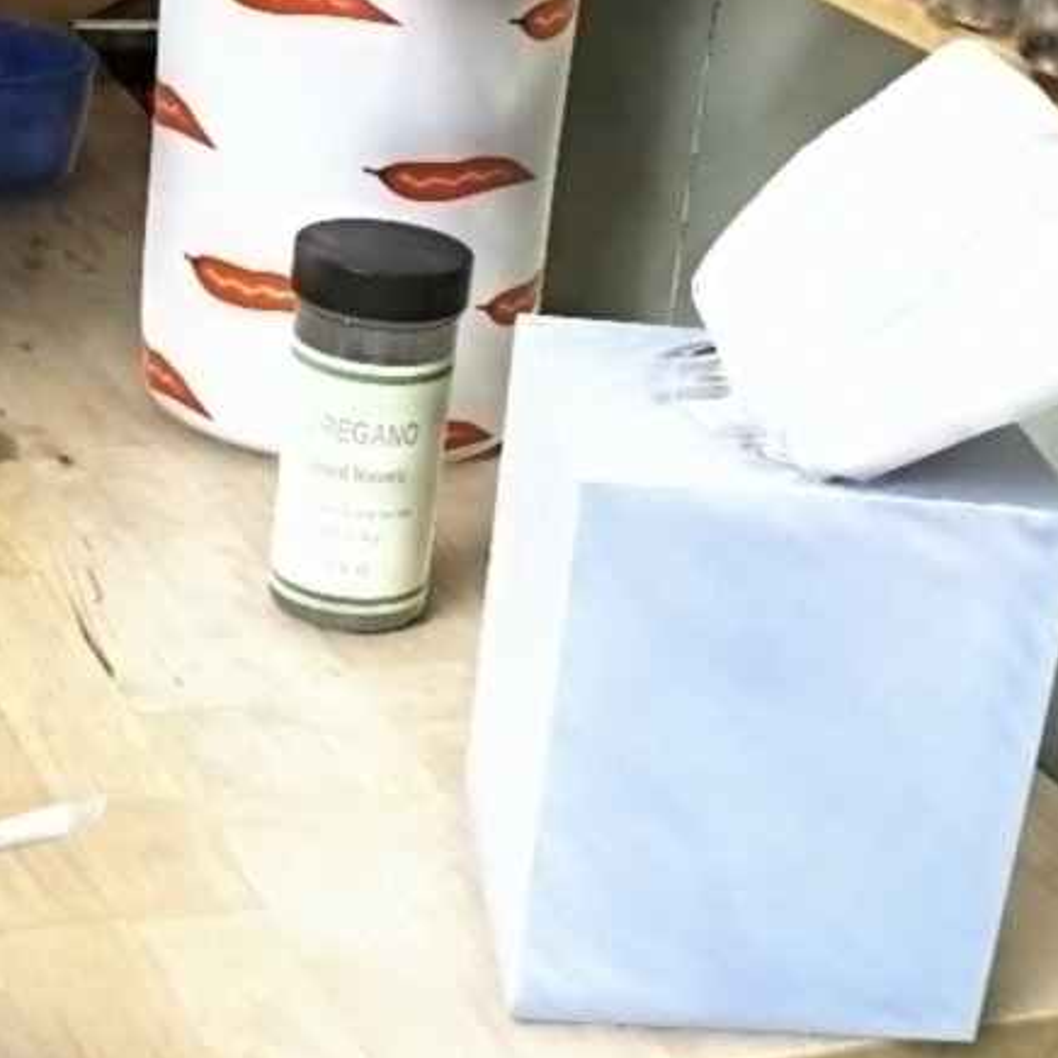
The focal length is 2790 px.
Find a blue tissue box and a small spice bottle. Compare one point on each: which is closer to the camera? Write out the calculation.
Blue tissue box: pixel (848, 539), depth ~ 58.9 cm
Small spice bottle: pixel (377, 391), depth ~ 77.4 cm
Compare the depths: 58.9 < 77.4
Closer to the camera: blue tissue box
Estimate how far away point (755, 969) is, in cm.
64.0
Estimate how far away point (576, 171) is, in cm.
103.2
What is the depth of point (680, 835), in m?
0.620
